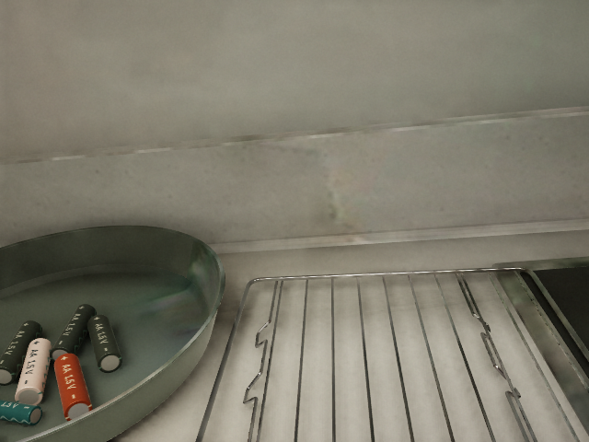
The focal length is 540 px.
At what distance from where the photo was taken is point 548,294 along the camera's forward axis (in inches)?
13.68

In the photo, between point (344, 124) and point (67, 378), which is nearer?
point (67, 378)

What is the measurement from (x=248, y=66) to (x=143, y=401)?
0.266m

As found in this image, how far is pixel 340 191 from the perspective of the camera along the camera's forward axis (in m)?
0.446

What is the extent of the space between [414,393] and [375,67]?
0.250 metres

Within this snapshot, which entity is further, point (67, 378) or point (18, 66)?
point (18, 66)

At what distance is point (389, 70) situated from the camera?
0.422m

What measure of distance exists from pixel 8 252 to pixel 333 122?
11.24 inches

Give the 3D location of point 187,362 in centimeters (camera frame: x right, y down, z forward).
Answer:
(-6.0, 7.9, 30.1)

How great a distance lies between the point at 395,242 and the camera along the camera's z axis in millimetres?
453

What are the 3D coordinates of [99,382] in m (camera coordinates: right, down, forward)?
(-0.117, 0.097, 0.321)

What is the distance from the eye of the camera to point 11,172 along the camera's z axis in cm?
45.7

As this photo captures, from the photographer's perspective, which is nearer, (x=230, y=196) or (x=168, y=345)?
(x=168, y=345)

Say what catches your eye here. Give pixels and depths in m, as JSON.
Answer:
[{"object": "battery", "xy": [102, 345], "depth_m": 0.331}, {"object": "wire rack", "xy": [233, 333], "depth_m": 0.337}]

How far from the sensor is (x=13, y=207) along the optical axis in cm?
47.0

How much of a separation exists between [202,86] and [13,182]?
185mm

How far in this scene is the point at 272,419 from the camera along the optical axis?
0.935 feet

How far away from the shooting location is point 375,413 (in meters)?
0.281
